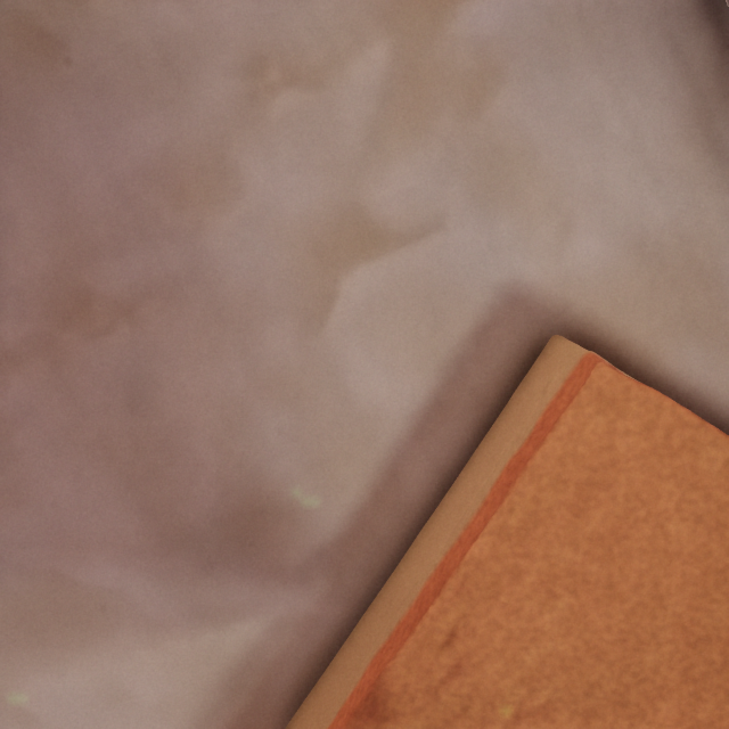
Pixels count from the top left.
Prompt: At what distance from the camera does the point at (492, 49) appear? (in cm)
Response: About 9.9cm

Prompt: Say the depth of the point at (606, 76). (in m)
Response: About 0.099m

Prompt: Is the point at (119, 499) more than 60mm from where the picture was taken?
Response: Yes

